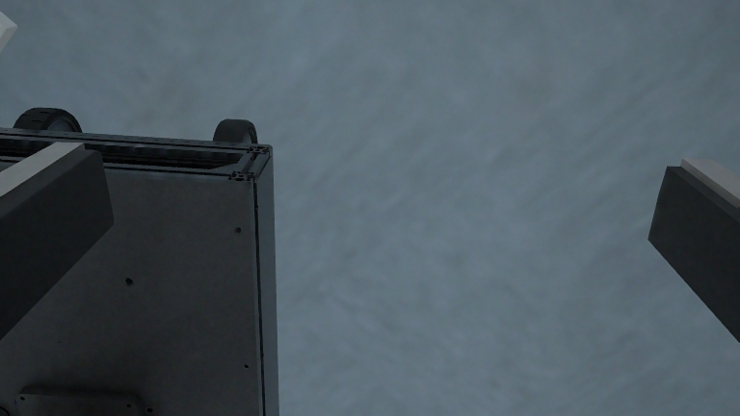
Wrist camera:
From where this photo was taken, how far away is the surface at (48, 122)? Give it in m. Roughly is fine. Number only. 0.89
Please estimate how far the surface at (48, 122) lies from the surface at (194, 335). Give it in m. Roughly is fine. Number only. 0.45
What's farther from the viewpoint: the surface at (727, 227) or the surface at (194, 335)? surface at (194, 335)
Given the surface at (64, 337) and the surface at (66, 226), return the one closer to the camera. surface at (66, 226)
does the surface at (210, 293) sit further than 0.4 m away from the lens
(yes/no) Yes
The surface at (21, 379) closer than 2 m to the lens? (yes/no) Yes
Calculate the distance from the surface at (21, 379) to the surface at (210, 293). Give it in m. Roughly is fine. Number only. 0.32
